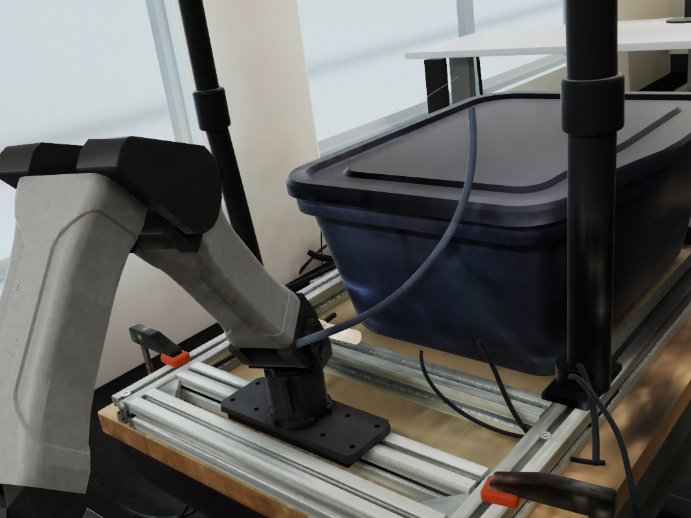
Along the viewing direction, how far away is the dark cord seen at column 599, row 402? Roughly is fine.
Answer: ~71 centimetres
What's the distance from my viewpoint to the surface at column 195, row 397? Roughly is fine.
Answer: ~95 centimetres
Does the surface at column 361, row 193 lie beyond 40 centimetres of the camera? (Y/N)
Answer: Y
how far away is the surface at column 252, row 384 from the camera in this shot
Roughly is fine.
Answer: ~89 centimetres
Along the optical axis, what's the offset from the surface at column 283, row 397 to the surface at column 425, row 141? Roughly is fine.
Answer: ~31 centimetres
How far apart are the dark cord seen at column 599, row 402 and the surface at column 361, row 193 in real space, point to point? Roughly is fine.
Answer: ~36 centimetres
